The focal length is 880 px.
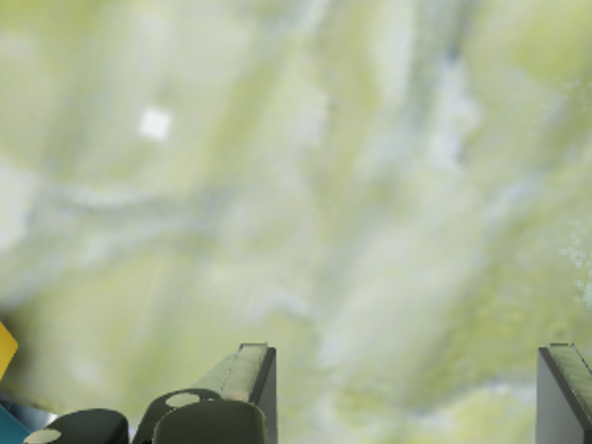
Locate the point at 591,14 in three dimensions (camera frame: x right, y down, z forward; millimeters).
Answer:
(73, -51, 208)

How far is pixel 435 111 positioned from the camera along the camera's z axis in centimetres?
22.4

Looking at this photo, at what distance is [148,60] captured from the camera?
222 mm

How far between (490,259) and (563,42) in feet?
0.216

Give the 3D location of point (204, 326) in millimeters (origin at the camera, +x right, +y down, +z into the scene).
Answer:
(-27, 30, 263)

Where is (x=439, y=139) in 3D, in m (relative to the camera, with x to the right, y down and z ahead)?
(0.038, -0.022, 0.228)

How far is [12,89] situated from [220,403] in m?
0.162

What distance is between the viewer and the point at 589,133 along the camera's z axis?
224mm

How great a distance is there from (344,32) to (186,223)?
0.070 metres

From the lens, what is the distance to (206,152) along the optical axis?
0.768ft

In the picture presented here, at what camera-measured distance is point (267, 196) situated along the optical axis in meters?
0.240

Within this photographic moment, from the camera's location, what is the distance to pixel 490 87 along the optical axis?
220 mm

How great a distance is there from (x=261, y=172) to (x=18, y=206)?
0.220ft

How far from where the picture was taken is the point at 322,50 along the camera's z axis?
0.218m

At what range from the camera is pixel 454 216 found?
0.786 feet

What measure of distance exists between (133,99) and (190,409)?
152 mm

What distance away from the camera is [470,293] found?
25.2 cm

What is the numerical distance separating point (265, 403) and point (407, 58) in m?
0.109
